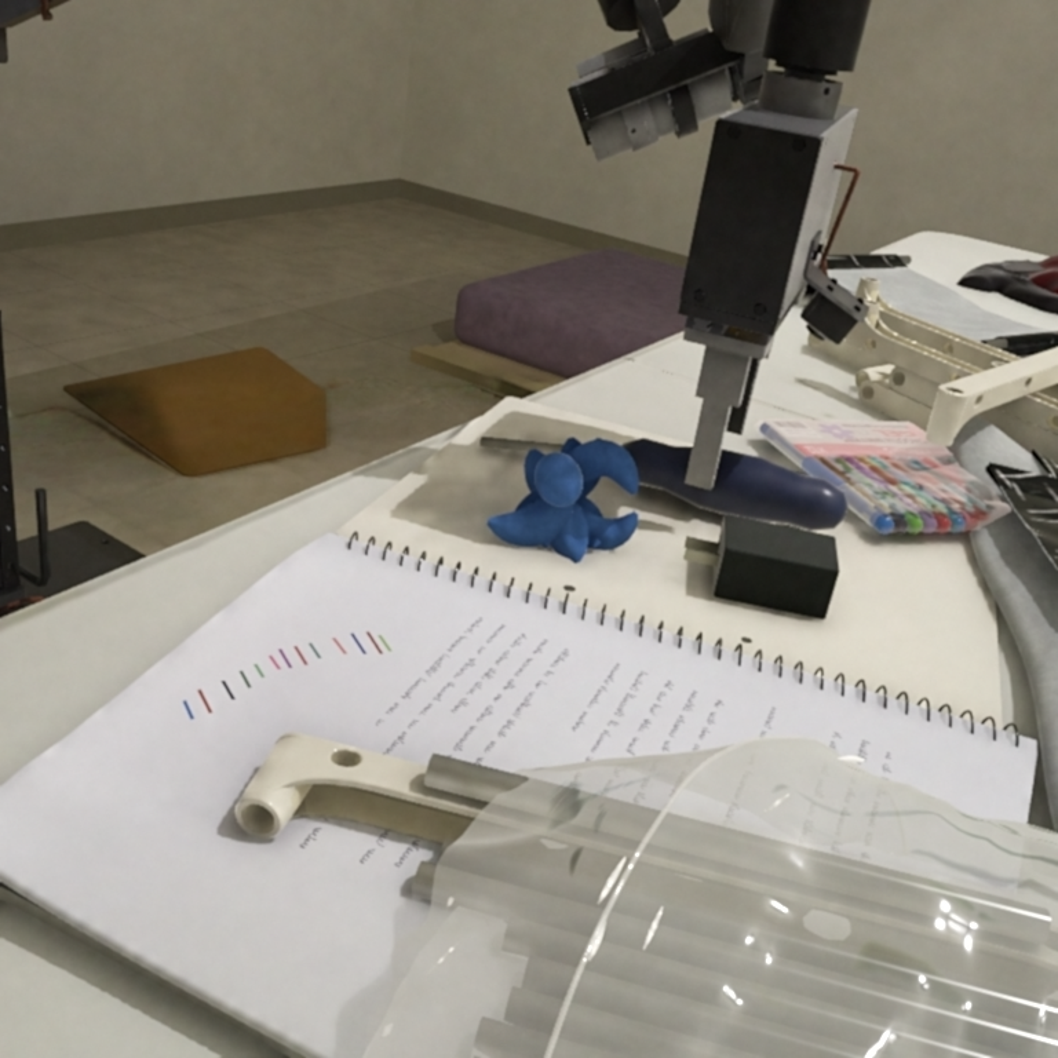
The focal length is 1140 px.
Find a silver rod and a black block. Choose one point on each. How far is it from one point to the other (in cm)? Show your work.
Silver rod: pixel (470, 777), depth ≈ 33.3 cm
Black block: pixel (810, 564), depth ≈ 50.6 cm
Gap across the image ≈ 15.3 cm
Depth gap = 50.6 - 33.3 = 17.3 cm
Straight-line distance = sqrt(gap across the image^2 + depth gap^2) = sqrt(15.3^2 + 17.3^2) = 23.1 cm
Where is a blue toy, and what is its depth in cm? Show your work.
Position in the image: (559, 488)
Edges: (554, 550), (586, 442)
Apparent span = sqrt((586 - 554)^2 + (550 - 442)^2) = 113 px
True span ≈ 5.4 cm
Distance from the camera = focal length * true span / apparent span = 1140 * 5.4 / 113 = 54.5 cm
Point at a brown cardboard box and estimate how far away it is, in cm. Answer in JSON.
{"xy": [204, 451], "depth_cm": 241.0}
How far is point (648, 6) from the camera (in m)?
0.807
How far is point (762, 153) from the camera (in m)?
0.462
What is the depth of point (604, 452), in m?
0.539
